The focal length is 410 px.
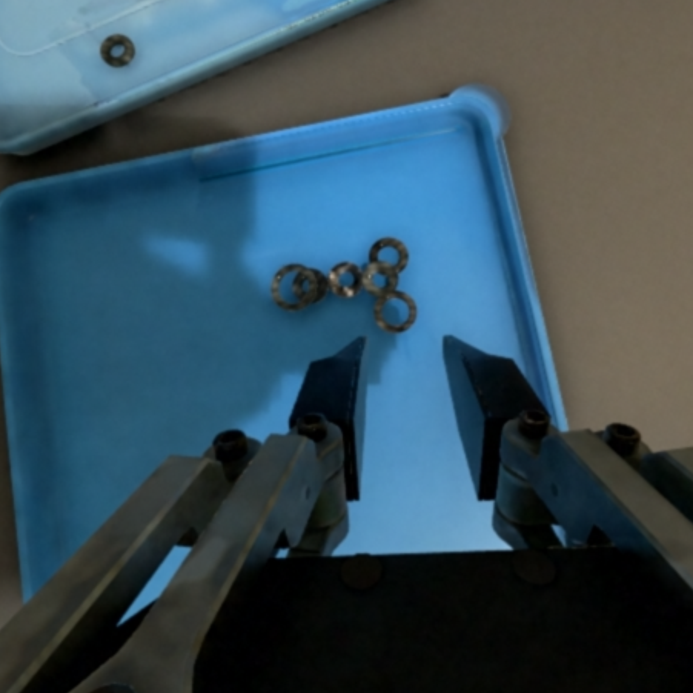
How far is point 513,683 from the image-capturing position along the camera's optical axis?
0.111 ft

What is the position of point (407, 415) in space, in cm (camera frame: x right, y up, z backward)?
(2.6, -2.8, -16.1)

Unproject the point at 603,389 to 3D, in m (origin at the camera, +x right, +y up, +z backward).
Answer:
(0.105, -0.018, -0.156)

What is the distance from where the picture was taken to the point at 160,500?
1.98 inches

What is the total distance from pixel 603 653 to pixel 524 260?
139 mm

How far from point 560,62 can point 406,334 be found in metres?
0.138

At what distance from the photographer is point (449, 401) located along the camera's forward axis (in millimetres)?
160

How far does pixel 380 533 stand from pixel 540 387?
0.083 meters

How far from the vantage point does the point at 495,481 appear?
8.0cm

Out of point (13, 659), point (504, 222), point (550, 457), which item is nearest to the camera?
point (13, 659)

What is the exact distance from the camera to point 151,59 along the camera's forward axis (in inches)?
7.57

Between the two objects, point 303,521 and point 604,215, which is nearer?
point 303,521

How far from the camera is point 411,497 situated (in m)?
0.157

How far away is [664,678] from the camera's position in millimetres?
32

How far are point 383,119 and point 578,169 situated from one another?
8.5 cm

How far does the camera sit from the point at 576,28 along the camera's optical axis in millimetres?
175

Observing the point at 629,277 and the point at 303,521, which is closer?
the point at 303,521

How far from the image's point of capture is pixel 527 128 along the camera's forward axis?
0.172 meters

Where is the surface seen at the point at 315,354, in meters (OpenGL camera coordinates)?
(-0.010, -0.004, -0.168)

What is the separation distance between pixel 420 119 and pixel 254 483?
6.48 inches

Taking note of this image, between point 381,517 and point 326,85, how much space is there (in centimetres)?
18.4

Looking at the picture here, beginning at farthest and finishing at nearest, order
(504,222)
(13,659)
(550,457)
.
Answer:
(504,222), (550,457), (13,659)

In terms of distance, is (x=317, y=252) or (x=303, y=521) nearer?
(x=303, y=521)
